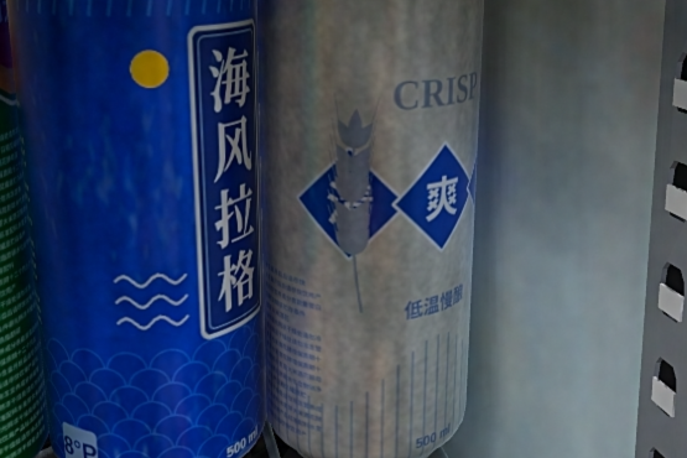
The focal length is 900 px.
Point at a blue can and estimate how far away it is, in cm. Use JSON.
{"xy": [162, 99], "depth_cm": 22.7}
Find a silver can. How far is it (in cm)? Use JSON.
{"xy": [409, 15], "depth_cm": 23.3}
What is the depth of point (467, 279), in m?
0.274
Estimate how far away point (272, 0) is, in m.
0.242
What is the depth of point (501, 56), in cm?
26.3
